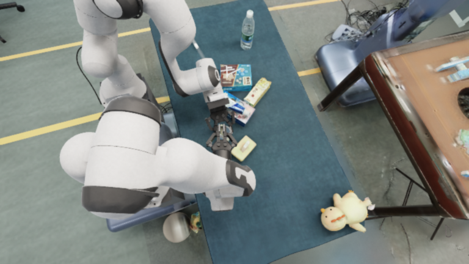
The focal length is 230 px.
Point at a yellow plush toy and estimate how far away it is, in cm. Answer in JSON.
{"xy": [339, 218], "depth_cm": 94.1}
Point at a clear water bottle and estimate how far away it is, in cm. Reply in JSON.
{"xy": [248, 29], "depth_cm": 116.1}
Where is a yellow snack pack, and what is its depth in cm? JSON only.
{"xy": [251, 98], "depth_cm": 114.6}
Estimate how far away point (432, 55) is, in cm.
140.6
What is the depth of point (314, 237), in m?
1.003
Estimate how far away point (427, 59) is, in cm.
139.3
